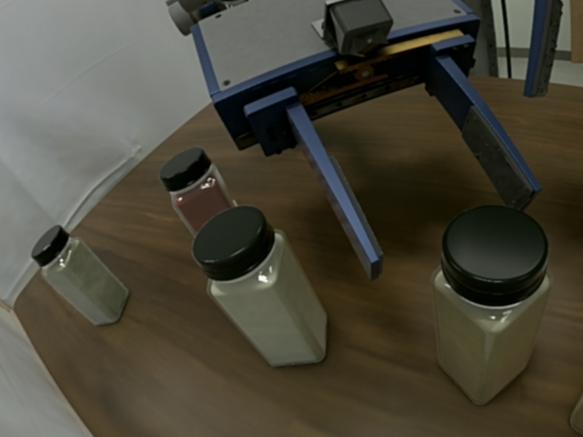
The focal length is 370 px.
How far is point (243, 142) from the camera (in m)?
0.19
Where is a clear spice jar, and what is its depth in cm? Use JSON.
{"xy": [282, 320], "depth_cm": 19.0}
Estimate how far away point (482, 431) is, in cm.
17.0
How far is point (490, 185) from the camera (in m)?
0.29
